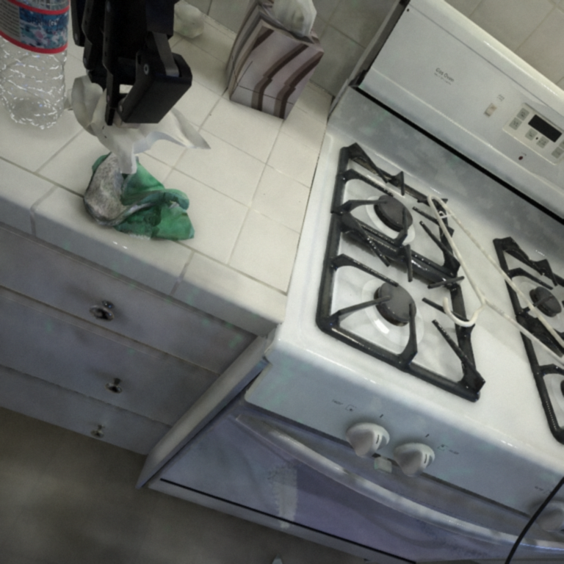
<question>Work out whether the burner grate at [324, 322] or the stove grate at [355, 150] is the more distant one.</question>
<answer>stove grate</answer>
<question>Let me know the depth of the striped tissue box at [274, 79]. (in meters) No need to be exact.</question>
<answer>0.62</answer>
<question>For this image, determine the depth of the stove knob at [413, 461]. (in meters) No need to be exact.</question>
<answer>0.50</answer>
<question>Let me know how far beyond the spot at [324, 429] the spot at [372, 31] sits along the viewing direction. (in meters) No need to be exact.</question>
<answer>0.24</answer>
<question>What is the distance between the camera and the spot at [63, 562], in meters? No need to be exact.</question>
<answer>0.92</answer>
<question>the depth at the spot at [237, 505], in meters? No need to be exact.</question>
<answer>0.90</answer>
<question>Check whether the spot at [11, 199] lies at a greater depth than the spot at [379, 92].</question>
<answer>Nope</answer>
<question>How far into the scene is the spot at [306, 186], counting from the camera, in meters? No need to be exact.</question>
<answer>0.61</answer>
